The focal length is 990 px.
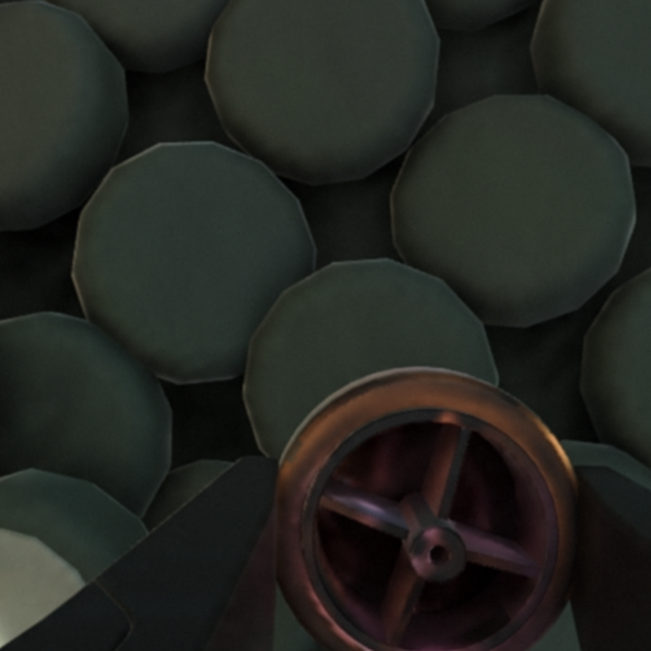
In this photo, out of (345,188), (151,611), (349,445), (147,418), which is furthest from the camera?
(345,188)

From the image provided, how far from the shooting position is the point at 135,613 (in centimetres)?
6.9

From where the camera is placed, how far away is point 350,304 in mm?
165

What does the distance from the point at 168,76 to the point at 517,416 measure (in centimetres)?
12.4

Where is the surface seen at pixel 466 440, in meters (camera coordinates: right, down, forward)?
(0.014, 0.011, 0.099)

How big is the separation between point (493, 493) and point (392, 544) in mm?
13

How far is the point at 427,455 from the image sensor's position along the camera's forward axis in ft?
0.365

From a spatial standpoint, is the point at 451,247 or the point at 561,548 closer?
the point at 561,548

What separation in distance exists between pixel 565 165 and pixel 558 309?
0.083 ft

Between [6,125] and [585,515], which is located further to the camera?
[6,125]

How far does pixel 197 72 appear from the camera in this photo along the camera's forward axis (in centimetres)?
19.8

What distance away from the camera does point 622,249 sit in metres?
0.177

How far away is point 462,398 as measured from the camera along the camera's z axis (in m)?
0.102

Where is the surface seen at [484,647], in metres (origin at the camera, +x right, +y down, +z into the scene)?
(0.016, 0.032, 0.100)

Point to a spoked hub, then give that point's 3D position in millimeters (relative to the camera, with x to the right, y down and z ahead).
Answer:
[470, 528], at (16, 22, 110)

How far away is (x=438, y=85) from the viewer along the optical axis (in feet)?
0.650

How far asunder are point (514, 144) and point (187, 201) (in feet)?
0.196

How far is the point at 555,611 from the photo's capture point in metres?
0.102
